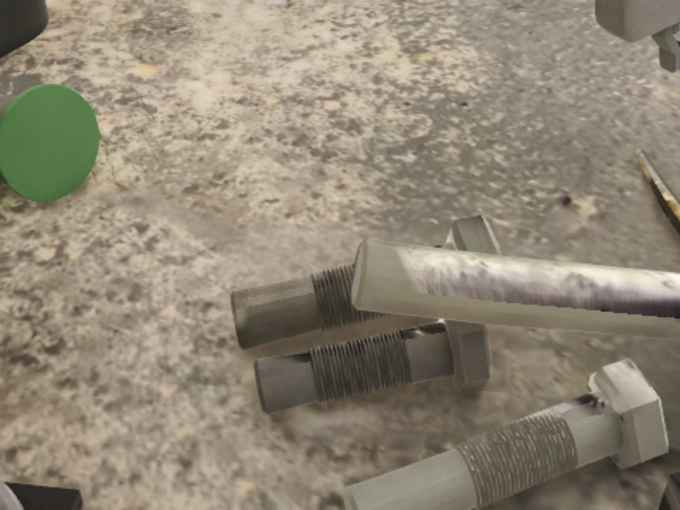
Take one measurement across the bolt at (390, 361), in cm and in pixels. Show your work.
Physical span ≈ 16.3 cm
Edges: (255, 378), (490, 350)
Span in pixels = √((490 - 255)² + (378 - 350)²) = 237 px
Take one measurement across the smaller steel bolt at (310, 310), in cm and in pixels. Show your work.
Physical span ≈ 4.1 cm
Edges: (303, 277), (315, 331)
Span in pixels = √((315 - 303)² + (331 - 277)²) = 55 px
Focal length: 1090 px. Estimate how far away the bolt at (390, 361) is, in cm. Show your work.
Distance = focal length × physical span / span in pixels = 1090 × 16.3 / 237 = 75.0 cm
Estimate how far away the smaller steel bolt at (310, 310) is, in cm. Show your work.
Distance = focal length × physical span / span in pixels = 1090 × 4.1 / 55 = 81.3 cm
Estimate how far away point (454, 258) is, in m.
0.724
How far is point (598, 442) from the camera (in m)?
0.708
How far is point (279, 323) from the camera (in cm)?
78.9
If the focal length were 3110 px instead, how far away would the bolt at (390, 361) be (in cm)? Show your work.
Distance = focal length × physical span / span in pixels = 3110 × 16.3 / 237 = 213.9 cm
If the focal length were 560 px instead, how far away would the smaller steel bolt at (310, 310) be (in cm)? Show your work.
Distance = focal length × physical span / span in pixels = 560 × 4.1 / 55 = 41.7 cm
